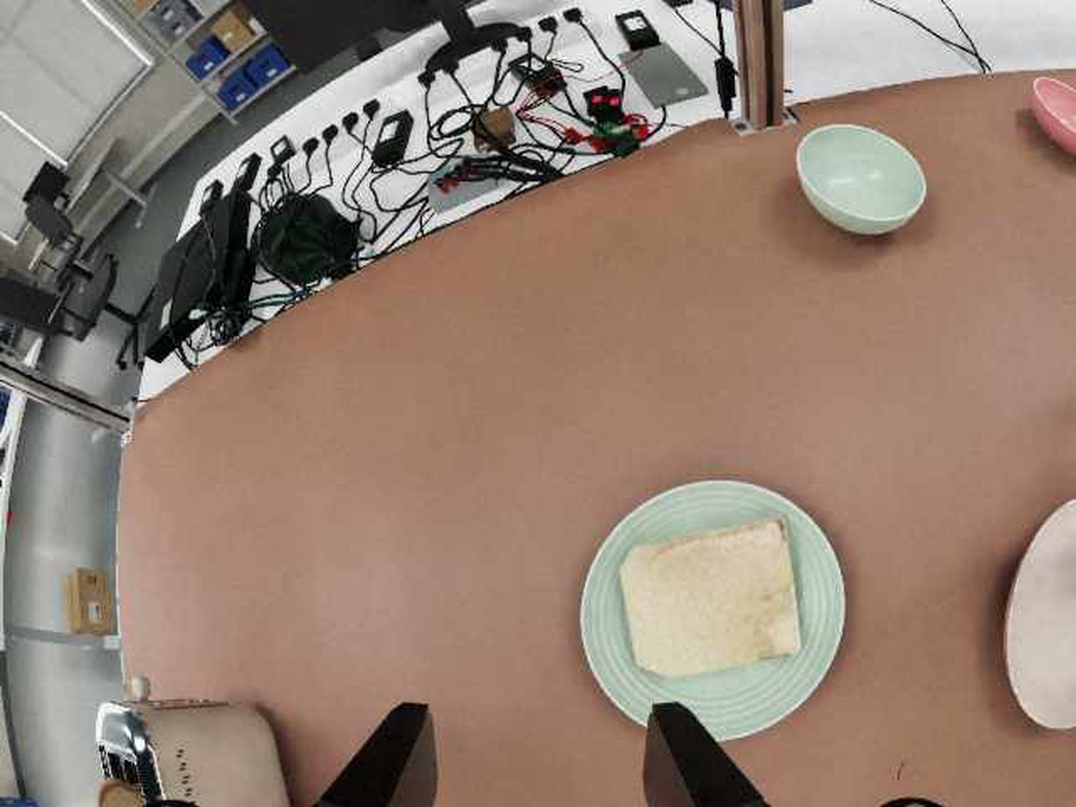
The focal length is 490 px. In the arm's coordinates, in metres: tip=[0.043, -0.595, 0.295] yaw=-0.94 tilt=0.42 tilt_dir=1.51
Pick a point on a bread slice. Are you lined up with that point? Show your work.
Bread slice: pixel (740, 607)
Spot straight below the gripper: (662, 626)
Offset right in the picture ≈ 0.058 m
Offset up in the picture ≈ 0.011 m
Picture right, in the arm's axes = (cos(yaw), sin(yaw)) = (cos(-0.94), sin(-0.94)) = (0.590, -0.808)
Picture up, in the arm's axes = (-sin(yaw), cos(yaw)) = (0.808, 0.590)
Move = offset right · picture right + offset up · picture up = 0.058 · (0.590, -0.808) + 0.011 · (0.808, 0.590) = (0.043, -0.040) m
New position = tip + move = (0.043, -0.595) + (0.043, -0.040) = (0.086, -0.635) m
Distance to move = √(0.043² + (-0.040)²) = 0.059 m
Lined up (within 0.02 m)? 0.059 ≥ 0.02, so no
